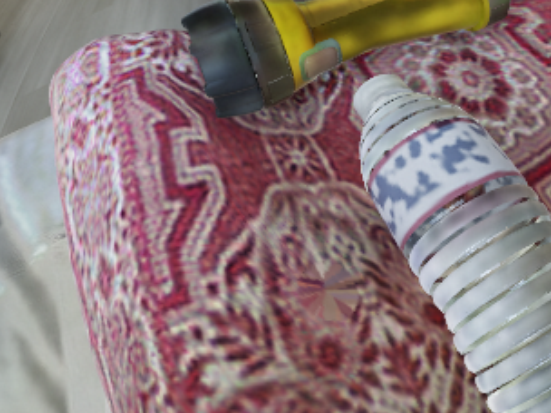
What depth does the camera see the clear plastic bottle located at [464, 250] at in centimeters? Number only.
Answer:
15.5
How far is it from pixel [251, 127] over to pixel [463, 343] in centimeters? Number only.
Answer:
15.5
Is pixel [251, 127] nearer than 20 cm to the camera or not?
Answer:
no
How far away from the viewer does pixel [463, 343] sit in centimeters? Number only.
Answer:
15.4
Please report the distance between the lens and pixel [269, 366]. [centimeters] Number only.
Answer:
17.3
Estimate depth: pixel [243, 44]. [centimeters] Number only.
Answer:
21.3
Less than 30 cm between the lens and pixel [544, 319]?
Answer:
yes
